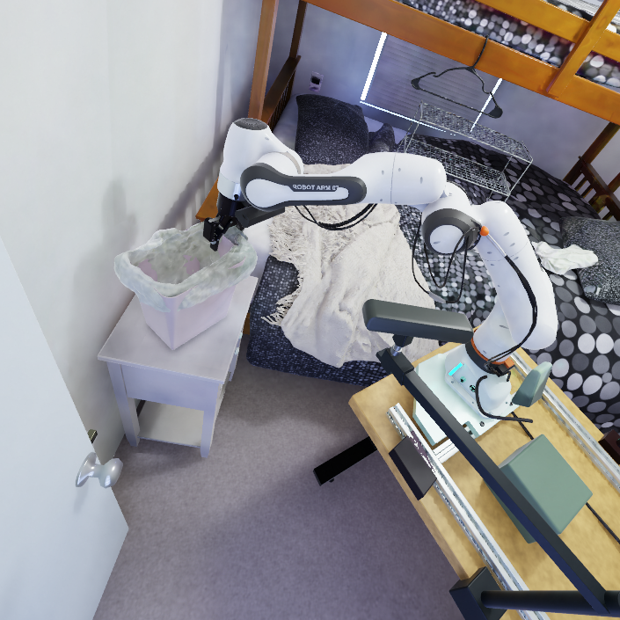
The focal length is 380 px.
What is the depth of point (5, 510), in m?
0.508
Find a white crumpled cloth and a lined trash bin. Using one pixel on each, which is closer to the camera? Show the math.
White crumpled cloth: pixel (558, 261), depth ≈ 175.1 cm
Lined trash bin: pixel (185, 285), depth ≈ 86.7 cm
Compare the depths: 86.7 < 175.1
Answer: lined trash bin
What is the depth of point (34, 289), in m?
0.693
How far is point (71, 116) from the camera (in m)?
0.667
